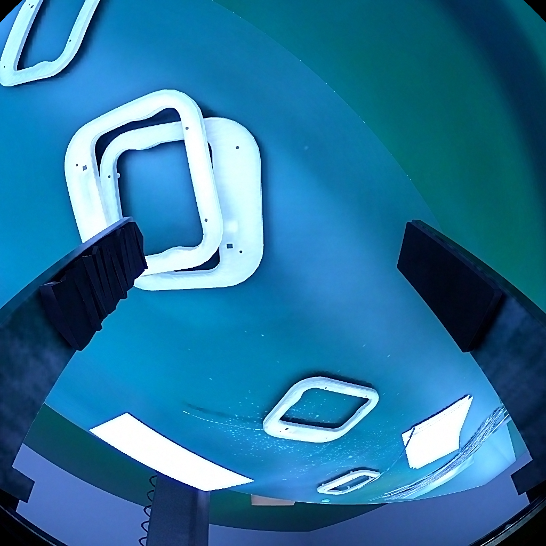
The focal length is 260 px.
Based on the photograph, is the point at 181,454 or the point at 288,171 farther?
the point at 181,454

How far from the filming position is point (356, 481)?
329mm

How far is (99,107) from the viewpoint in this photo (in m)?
0.103

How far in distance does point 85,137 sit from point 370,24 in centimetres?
18.0

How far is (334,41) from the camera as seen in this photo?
10.1cm

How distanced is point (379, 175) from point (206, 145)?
9.9 cm

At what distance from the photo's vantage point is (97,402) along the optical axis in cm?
19.7

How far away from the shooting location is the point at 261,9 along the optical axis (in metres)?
0.090

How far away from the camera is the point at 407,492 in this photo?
1.419 feet

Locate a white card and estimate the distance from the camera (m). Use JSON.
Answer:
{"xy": [125, 439], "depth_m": 0.223}

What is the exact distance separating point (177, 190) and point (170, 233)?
2.5 centimetres

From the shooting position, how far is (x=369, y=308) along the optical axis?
172 millimetres

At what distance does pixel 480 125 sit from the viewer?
121 millimetres

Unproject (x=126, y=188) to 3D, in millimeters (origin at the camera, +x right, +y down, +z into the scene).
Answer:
(-85, -49, 126)

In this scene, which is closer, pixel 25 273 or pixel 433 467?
pixel 25 273

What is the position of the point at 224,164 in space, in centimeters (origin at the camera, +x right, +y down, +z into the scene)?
(-2.4, -5.4, 11.8)

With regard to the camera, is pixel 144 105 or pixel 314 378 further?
pixel 314 378

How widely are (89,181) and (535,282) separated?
0.425m
